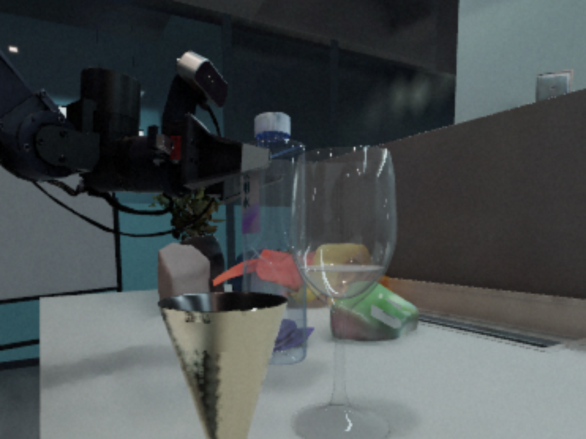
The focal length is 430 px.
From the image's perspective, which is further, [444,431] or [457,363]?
[457,363]

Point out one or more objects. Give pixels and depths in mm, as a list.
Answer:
- long brown box (462, 305): 756 mm
- clear stemmed glass (334, 183): 281 mm

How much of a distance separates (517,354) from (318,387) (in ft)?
0.89

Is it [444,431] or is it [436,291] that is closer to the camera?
[444,431]

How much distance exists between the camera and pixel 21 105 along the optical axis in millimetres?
371

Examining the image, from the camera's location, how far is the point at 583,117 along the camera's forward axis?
0.65 m

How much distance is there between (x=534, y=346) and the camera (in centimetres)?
54.4

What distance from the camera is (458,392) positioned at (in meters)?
0.38

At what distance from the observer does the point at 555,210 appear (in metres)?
0.67

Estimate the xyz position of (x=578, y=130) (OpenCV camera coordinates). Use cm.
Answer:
(39.5, -11.6, 65.6)

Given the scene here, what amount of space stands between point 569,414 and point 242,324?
344mm

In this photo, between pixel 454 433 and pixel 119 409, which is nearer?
pixel 454 433

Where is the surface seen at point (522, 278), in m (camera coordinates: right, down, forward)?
(0.362, 0.102, 0.706)

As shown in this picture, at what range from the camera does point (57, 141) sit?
1.252 ft

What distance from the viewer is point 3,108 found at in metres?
0.36

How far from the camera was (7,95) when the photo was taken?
0.36 meters

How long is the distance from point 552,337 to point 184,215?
75.6cm

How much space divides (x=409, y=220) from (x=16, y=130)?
72.9cm
